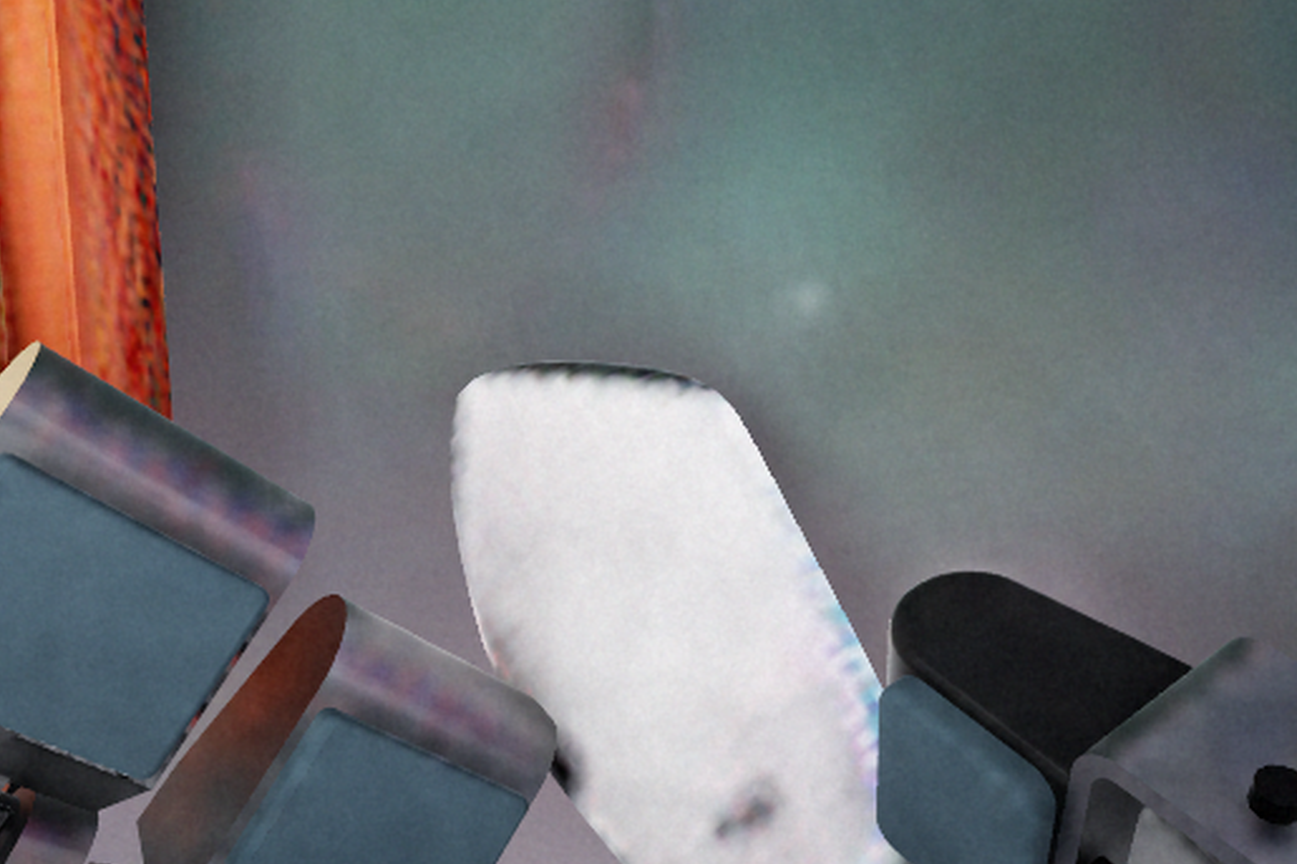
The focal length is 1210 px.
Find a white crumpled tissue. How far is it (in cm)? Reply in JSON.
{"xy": [630, 575], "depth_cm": 11.8}
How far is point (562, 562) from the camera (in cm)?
12.2
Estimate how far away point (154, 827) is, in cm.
11.2
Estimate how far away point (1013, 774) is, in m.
0.10
